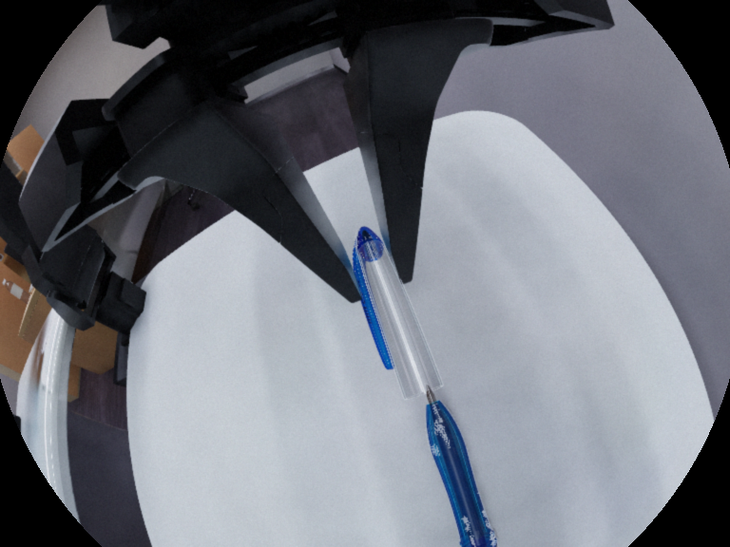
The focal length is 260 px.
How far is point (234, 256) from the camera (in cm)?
20.0
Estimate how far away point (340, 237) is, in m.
0.177
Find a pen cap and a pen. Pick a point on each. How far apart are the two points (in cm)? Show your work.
Pen cap: at (406, 335), depth ≈ 7.1 cm
Pen: at (457, 487), depth ≈ 4.8 cm
Offset in the image plane ≈ 3.9 cm
Depth offset = 7.1 − 4.8 = 2.3 cm
Straight-line distance = √(offset in the image plane² + depth offset²) = √(3.9² + 2.3²) = 4.5 cm
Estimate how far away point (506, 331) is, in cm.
11.7
